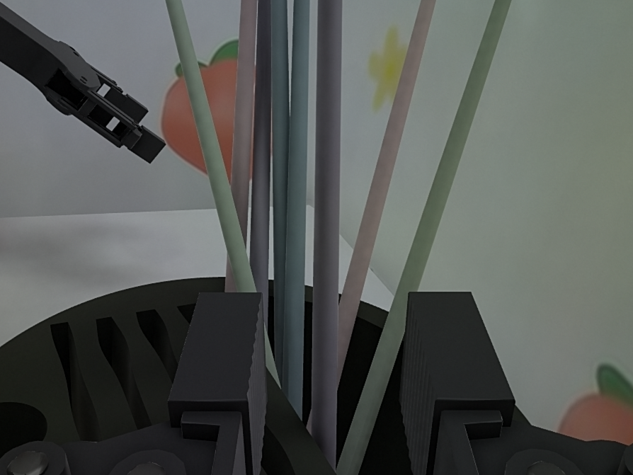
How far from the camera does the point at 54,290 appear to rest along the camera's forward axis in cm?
49.7

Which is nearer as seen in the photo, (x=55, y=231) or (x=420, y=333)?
(x=420, y=333)

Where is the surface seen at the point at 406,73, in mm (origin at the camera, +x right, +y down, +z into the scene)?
(24, -43, 164)

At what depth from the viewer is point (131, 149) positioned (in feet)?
1.404

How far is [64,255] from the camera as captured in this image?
21.37 inches

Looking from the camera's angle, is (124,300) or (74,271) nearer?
(124,300)

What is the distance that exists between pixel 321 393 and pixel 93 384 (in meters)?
0.055

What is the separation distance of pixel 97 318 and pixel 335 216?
0.090m

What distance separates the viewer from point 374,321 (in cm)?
18.9

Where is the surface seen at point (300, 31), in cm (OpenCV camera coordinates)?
(-0.4, -5.0, 15.2)

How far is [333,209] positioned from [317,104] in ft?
0.064

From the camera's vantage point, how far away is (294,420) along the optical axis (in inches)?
5.82

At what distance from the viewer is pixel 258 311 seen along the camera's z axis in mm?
74

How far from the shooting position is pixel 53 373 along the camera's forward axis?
149 mm

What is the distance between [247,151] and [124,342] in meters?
0.061

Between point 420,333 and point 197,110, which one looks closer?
point 420,333

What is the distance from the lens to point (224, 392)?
0.061 meters
